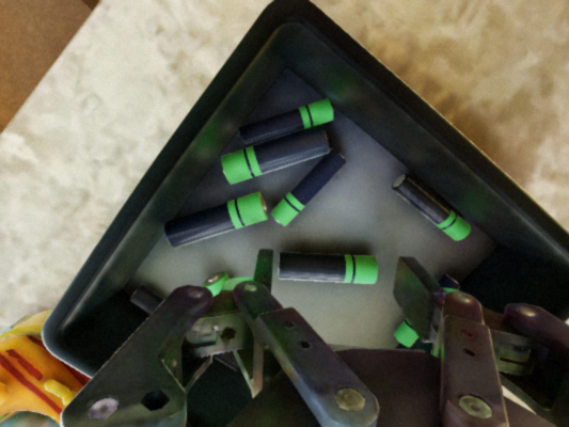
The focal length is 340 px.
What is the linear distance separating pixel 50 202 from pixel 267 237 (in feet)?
0.38

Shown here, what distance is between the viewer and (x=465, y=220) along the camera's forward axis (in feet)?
0.59

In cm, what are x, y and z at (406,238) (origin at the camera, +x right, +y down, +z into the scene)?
(6.4, 1.3, 18.1)

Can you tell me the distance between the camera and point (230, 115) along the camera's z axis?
5.48 inches

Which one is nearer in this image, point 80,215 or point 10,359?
point 10,359

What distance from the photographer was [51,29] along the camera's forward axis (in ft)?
2.20

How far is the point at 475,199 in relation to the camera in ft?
0.49

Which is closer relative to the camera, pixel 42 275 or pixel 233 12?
pixel 233 12

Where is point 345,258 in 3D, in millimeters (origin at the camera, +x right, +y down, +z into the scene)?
(30, 23, 172)

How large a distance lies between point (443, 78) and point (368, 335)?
14.1 centimetres

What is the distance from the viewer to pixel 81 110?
0.17 meters

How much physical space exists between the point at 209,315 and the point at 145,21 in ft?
0.45

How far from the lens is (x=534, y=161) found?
7.09 inches

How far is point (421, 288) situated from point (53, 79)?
0.638ft

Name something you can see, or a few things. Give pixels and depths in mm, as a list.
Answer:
- battery (288,267): 169 mm

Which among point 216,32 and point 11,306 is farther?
point 11,306

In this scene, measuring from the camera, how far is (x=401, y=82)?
0.394ft

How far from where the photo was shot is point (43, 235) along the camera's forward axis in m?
0.18
